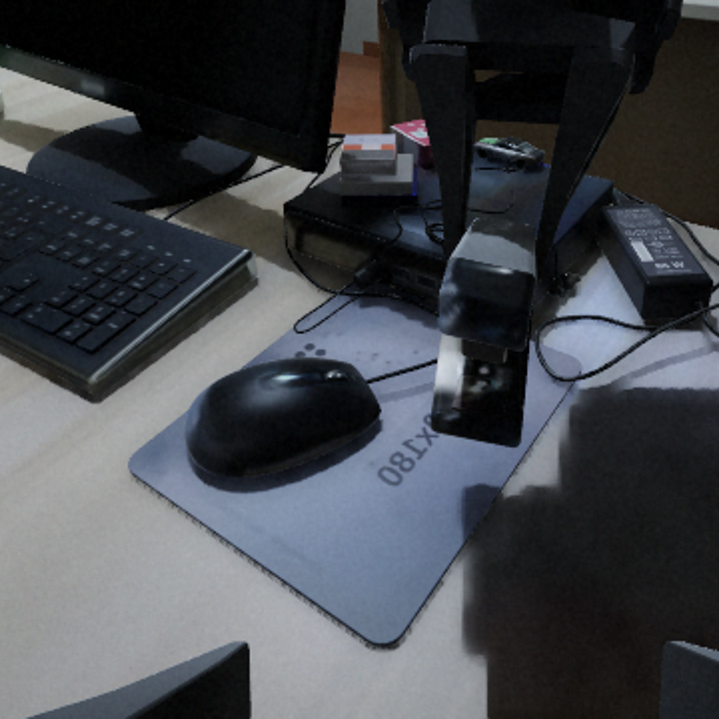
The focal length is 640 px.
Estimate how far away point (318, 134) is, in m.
0.44
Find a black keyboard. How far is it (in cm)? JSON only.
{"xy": [108, 276], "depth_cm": 45.0}
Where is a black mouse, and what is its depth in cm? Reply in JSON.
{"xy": [252, 428], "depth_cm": 32.0}
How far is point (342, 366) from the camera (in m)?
0.37
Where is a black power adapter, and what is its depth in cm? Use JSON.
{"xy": [628, 224], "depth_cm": 46.6}
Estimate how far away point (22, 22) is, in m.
0.63
